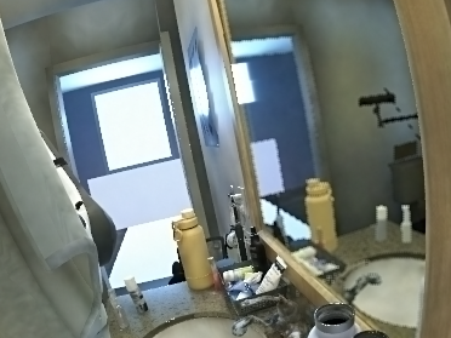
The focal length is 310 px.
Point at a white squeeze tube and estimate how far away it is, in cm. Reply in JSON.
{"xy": [270, 281], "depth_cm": 77.7}
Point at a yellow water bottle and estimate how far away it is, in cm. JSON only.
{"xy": [194, 256], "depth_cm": 94.2}
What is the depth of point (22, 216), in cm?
10.8
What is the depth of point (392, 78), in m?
0.293
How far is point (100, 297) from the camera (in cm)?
16.6
